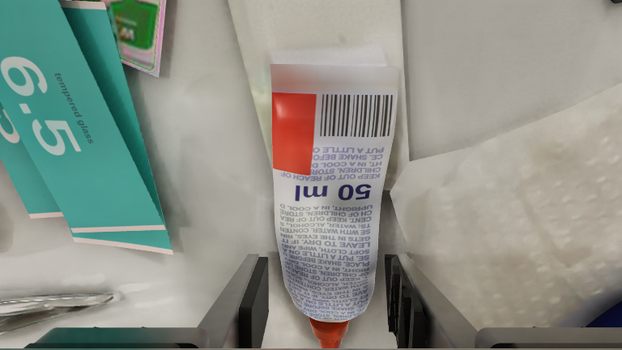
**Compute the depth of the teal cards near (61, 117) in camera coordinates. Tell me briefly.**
Relative to the camera, the teal cards near (61, 117) sits at a depth of 14.4 centimeters.

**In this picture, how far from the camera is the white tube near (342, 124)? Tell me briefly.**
Looking through the camera, the white tube near (342, 124) is about 14.4 centimeters away.

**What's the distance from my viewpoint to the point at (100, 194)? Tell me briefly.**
The distance between the lens and the point at (100, 194) is 15.6 centimeters.

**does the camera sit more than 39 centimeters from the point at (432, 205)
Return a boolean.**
false

